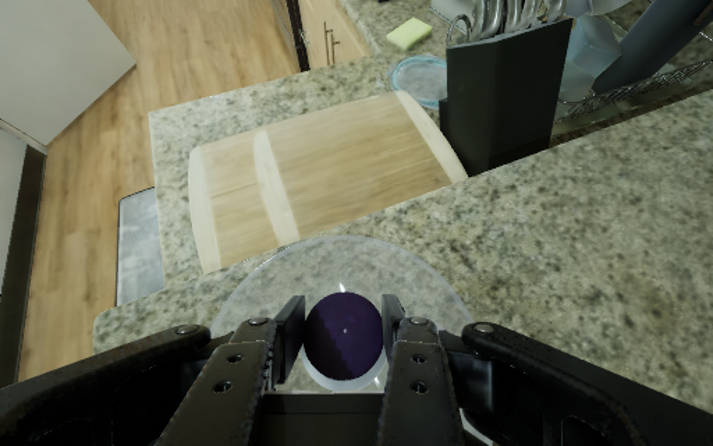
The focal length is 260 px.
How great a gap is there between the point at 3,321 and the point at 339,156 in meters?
1.703

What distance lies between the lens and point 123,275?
0.615 m

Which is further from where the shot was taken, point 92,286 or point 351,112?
point 92,286

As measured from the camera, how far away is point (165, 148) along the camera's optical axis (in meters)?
0.521

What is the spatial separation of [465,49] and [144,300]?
0.536 metres

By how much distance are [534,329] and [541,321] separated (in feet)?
0.043

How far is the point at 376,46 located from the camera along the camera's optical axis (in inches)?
25.78

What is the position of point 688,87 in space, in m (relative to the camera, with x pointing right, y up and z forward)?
(0.747, 0.306, 0.575)

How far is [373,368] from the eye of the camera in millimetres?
129

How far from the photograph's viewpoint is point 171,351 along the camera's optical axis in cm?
6.7

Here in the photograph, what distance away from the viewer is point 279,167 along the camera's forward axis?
18.66 inches

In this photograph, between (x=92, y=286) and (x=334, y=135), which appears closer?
(x=334, y=135)

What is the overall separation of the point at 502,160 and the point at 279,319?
46.0cm

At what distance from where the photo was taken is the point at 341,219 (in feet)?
1.415

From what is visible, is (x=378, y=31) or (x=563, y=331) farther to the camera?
(x=378, y=31)

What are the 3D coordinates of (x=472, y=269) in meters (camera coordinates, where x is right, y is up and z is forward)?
(0.137, -0.055, 0.301)

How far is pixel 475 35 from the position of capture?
0.384 metres
